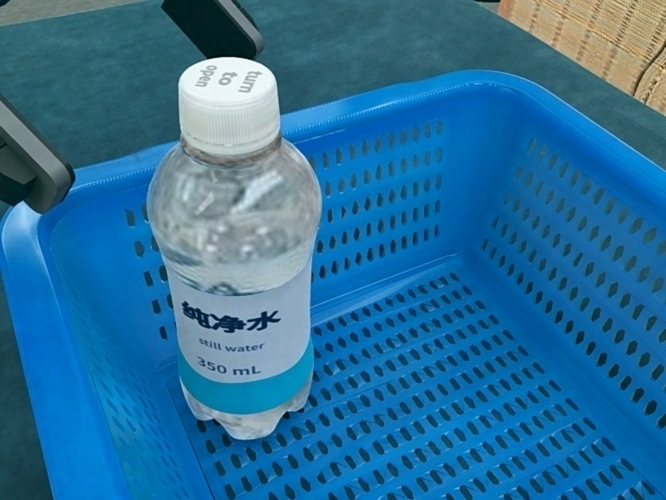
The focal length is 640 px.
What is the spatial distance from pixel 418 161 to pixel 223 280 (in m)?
0.166

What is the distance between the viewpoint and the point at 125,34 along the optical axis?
57.1cm

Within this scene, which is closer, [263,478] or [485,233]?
[263,478]

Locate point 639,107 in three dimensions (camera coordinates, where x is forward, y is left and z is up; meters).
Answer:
(0.527, -0.253, 0.118)

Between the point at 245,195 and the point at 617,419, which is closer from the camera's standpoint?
the point at 245,195

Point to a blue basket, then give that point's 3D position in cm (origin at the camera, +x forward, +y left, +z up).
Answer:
(69, 359), at (19.6, 8.1, -3.4)

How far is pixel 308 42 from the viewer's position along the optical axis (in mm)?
579

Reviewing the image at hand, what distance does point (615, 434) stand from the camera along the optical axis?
0.996 feet

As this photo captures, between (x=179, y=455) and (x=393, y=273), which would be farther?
(x=393, y=273)

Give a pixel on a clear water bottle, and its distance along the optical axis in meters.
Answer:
(266, 226), 0.200 meters

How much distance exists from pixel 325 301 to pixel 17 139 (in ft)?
0.692

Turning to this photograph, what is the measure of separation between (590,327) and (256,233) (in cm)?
19.6

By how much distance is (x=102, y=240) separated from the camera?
273mm

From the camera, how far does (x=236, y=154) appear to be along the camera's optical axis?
0.628 ft

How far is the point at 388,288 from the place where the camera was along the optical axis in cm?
36.4

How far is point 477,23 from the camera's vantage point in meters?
0.627

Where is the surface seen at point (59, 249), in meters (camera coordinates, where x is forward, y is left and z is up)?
(0.250, 0.107, 0.000)

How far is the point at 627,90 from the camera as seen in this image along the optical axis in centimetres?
118.9

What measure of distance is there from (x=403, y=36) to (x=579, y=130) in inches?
12.99
